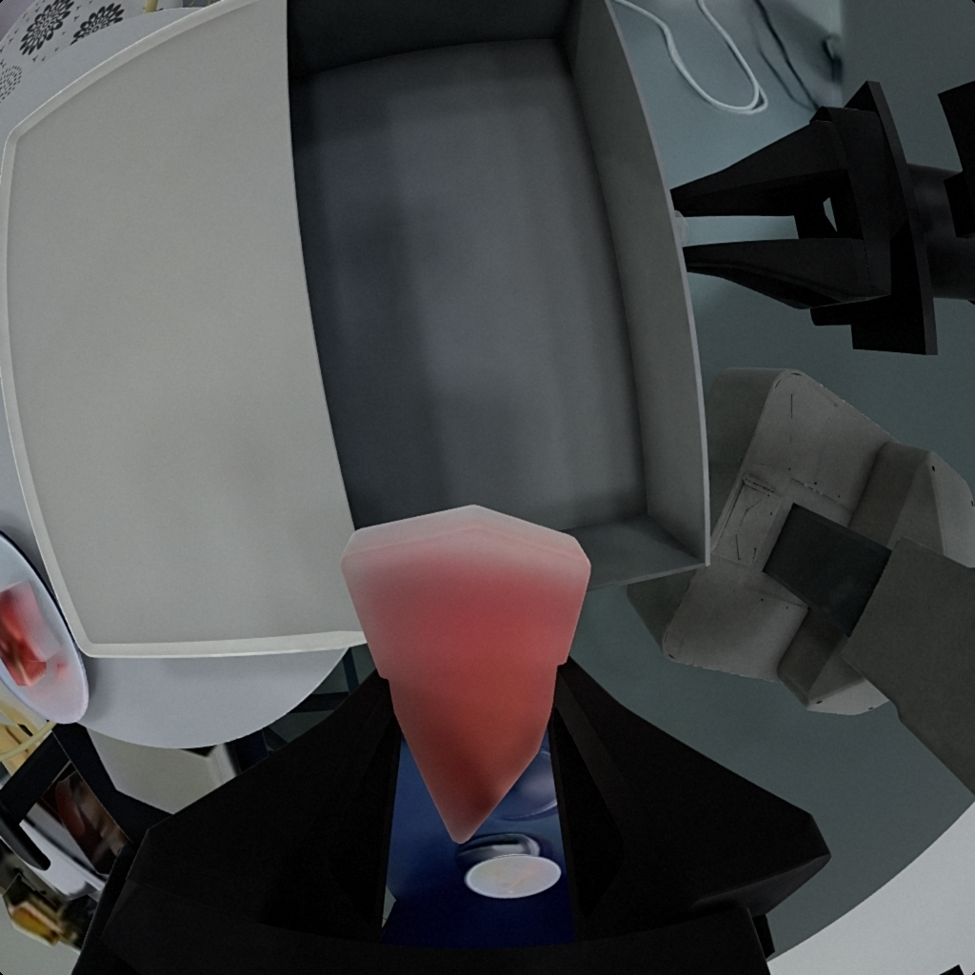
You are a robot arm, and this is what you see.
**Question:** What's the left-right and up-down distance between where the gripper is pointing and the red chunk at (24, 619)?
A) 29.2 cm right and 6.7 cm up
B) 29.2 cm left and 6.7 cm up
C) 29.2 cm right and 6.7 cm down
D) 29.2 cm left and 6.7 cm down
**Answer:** D)

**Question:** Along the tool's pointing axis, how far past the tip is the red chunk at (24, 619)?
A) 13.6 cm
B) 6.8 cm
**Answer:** B)

